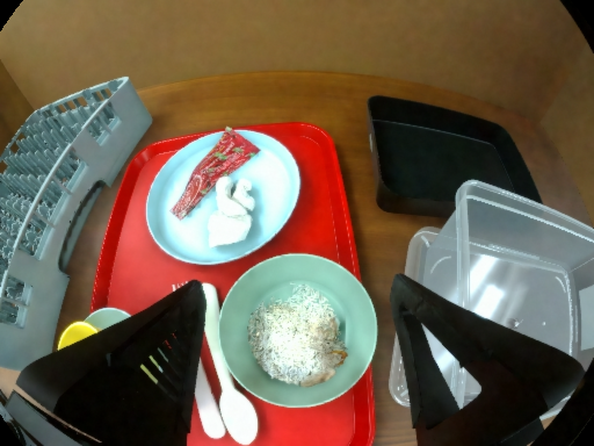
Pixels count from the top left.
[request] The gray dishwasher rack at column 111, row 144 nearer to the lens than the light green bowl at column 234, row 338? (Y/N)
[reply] N
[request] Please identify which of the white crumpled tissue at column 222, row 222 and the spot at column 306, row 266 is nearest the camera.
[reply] the spot at column 306, row 266
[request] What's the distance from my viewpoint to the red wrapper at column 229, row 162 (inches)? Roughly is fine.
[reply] 11 in
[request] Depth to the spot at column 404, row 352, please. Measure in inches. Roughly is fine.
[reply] 3 in
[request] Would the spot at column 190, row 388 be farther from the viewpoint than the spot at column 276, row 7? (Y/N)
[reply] N
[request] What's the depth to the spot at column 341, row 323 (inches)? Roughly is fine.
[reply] 8 in
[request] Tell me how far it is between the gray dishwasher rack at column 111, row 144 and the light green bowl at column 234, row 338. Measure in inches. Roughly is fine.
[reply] 14 in
